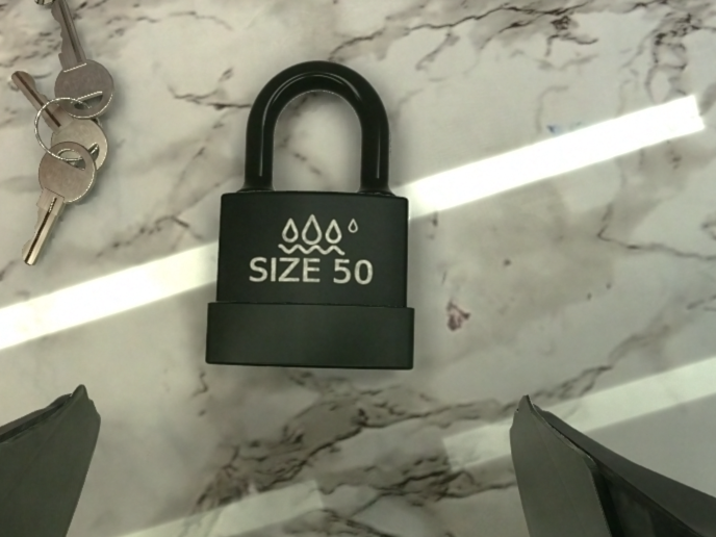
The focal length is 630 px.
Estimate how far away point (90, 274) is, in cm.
19.6
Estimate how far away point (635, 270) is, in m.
0.191
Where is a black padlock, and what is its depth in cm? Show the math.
Position in the image: (295, 309)
Opposite edges: (309, 368), (316, 60)
Span in pixels = √((316 − 309)² + (368 − 60)²) = 308 px
True span ≈ 8.8 cm
Depth = focal length × true span / span in pixels = 630 × 8.8 / 308 = 18.0 cm
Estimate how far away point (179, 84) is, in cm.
19.6
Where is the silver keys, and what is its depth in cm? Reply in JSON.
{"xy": [85, 82], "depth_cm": 19.2}
